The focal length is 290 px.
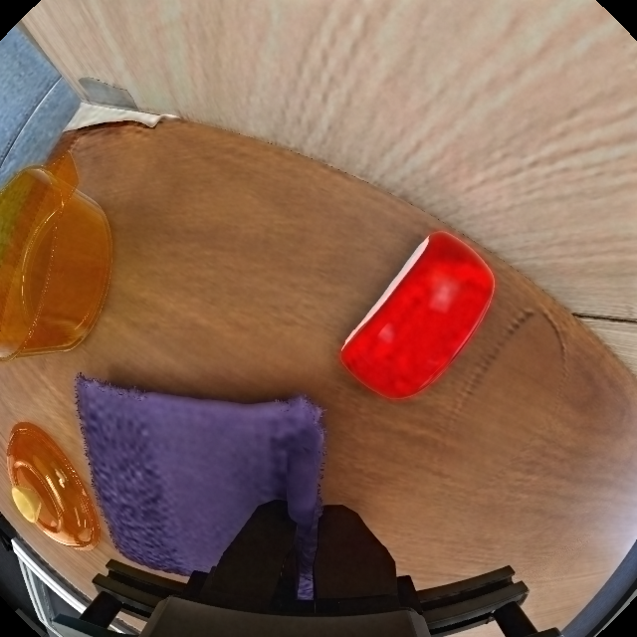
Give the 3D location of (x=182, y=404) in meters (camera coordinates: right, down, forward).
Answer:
(-0.045, 0.028, 0.086)

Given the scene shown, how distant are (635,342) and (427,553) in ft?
0.477

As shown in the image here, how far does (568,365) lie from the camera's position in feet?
0.341

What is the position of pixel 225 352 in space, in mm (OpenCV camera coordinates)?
(-35, 13, 104)

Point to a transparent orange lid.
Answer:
(42, 483)

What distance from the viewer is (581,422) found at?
0.338 feet

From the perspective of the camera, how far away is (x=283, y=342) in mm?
104

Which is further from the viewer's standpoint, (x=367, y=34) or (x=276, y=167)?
(x=276, y=167)

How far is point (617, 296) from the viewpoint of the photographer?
6.9cm

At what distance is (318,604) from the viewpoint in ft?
0.115

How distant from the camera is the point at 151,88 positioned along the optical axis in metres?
0.084

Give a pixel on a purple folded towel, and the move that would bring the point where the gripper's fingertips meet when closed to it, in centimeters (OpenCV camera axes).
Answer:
(172, 454), offset (-4.8, -1.9, 0.6)

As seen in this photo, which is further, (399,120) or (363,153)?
(363,153)

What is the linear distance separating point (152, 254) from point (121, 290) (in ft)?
0.070

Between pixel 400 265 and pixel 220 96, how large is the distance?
0.312ft

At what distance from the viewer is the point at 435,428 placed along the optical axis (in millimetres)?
103

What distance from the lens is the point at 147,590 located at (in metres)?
0.038

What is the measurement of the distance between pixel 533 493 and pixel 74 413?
237 millimetres

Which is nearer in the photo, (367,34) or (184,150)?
(367,34)
